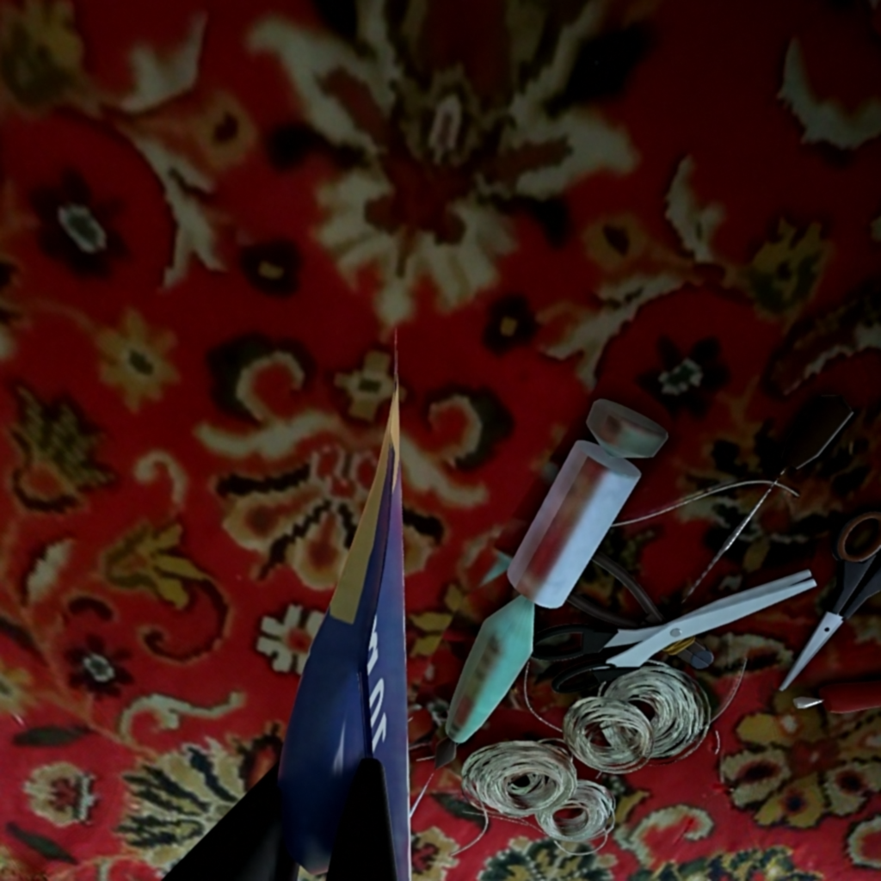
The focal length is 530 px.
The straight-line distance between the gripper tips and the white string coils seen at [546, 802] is 11 inches.
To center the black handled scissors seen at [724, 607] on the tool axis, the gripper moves 6 inches right and 3 inches down.
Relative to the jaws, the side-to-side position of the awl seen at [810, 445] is 7 inches right.
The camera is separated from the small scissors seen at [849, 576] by 11 inches.
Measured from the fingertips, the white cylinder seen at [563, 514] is 7 inches away.
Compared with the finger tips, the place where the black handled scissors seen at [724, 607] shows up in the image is higher.
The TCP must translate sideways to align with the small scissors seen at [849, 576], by 9 inches right.
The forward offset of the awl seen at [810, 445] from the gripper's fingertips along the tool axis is 7 inches.
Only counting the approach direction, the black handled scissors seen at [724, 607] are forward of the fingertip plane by 7 inches.
